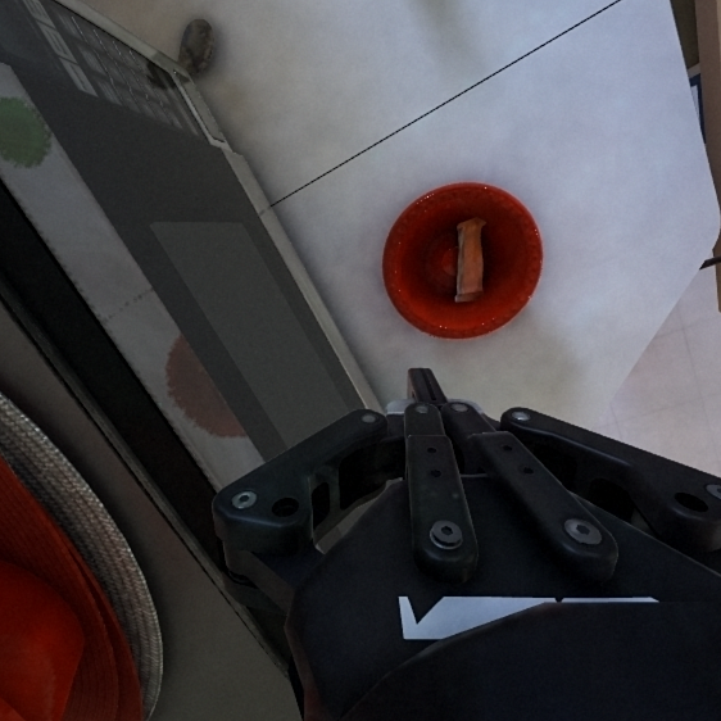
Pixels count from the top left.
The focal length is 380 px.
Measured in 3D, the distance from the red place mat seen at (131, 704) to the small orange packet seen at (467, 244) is 43cm.
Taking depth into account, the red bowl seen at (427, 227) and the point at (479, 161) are 8cm apart.
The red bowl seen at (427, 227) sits 38cm from the camera.
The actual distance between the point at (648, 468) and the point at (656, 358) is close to 128cm.
